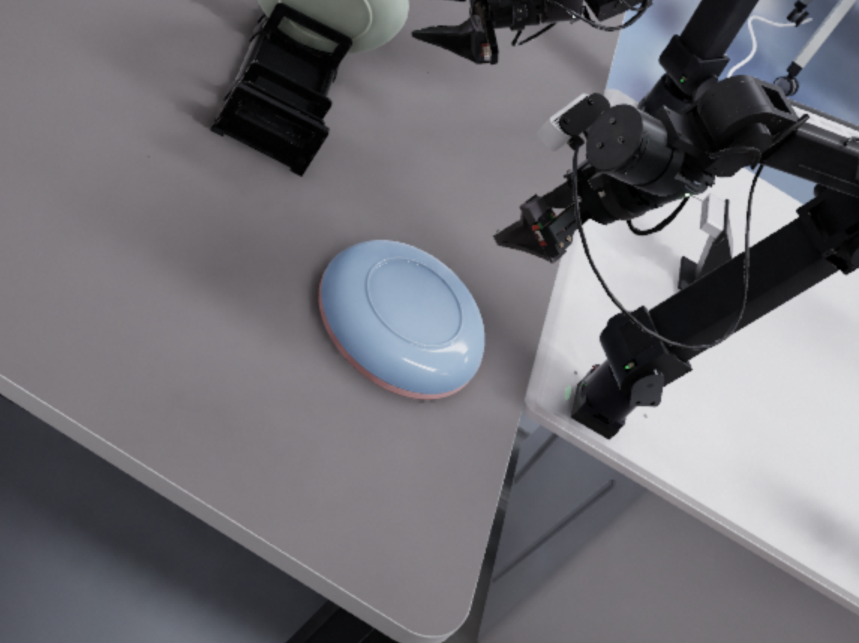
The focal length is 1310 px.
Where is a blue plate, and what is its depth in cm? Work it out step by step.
Location: (396, 342)
Endpoints: (340, 252), (468, 380)
Apparent span = √((468 − 340)² + (380 − 252)²) = 181 px
True span ≈ 19.3 cm
Depth = focal length × true span / apparent span = 1310 × 19.3 / 181 = 139.7 cm
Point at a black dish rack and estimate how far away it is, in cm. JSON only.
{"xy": [261, 98], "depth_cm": 145.9}
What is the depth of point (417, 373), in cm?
135.7
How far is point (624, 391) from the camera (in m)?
1.38
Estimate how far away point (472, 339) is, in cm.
141.8
